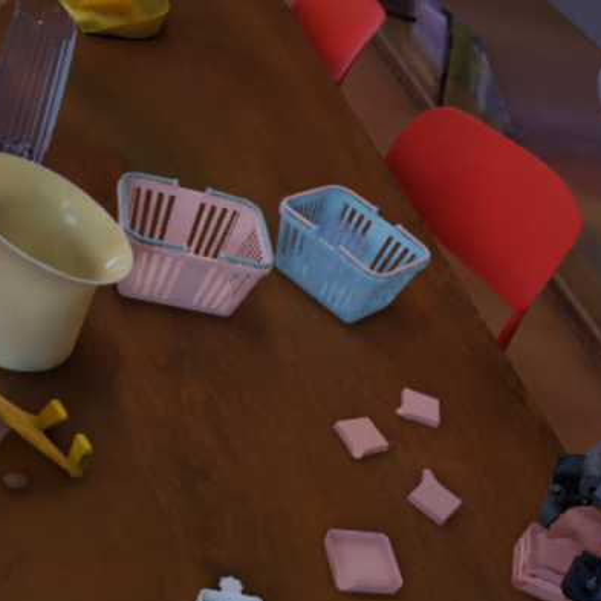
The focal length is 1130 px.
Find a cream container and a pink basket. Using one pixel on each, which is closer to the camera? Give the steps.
Cream container: at (14, 292), depth ≈ 96.1 cm
Pink basket: at (185, 282), depth ≈ 116.0 cm
Comparison: 96.1 < 116.0
Closer: cream container
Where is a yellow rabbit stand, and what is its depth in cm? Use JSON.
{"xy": [0, 418], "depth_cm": 89.2}
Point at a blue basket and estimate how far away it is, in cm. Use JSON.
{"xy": [337, 294], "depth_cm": 129.1}
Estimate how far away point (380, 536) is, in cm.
102.5
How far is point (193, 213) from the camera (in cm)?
124.1
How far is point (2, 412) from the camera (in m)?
0.853
